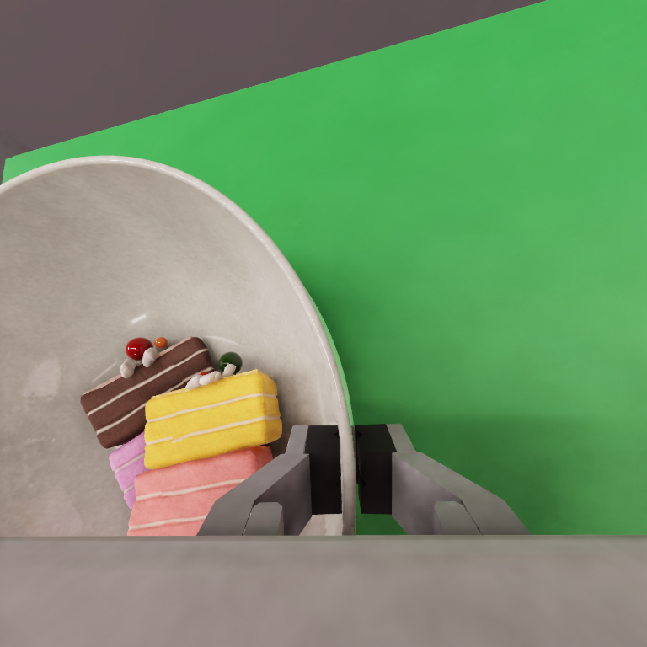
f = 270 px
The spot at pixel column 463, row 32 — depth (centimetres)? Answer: around 16.9 centimetres
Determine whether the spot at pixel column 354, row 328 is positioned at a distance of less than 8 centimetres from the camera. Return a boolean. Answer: false
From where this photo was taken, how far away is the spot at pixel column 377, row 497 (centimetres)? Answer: around 7.0 centimetres
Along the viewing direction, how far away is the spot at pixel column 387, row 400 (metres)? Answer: around 0.151 metres
